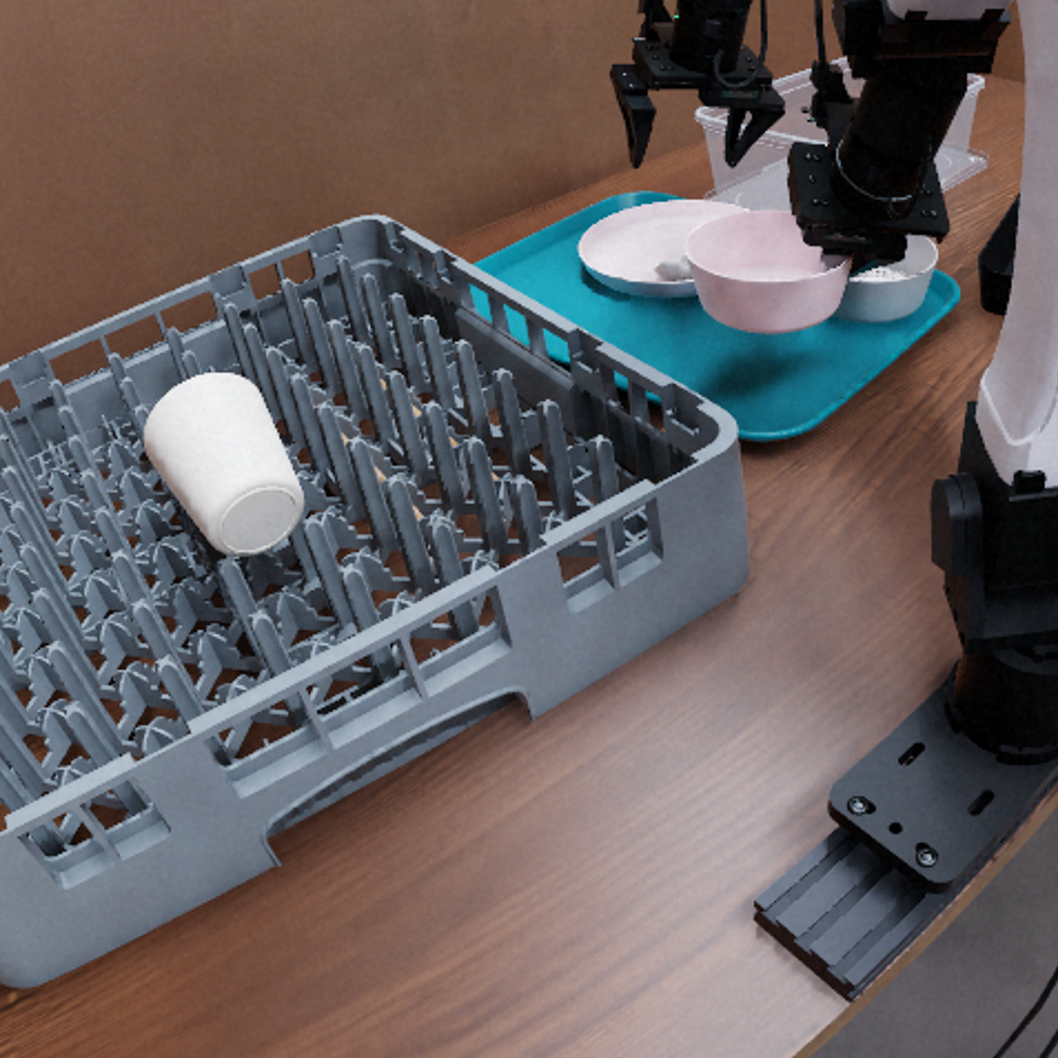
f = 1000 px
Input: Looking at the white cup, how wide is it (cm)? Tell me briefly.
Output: Approximately 6.6 cm.
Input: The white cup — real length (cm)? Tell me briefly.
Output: Around 10.5 cm, longest side.
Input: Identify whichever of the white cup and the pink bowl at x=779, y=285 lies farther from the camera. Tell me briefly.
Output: That would be the pink bowl.
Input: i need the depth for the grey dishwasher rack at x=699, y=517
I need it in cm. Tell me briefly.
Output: Close to 53.0 cm.
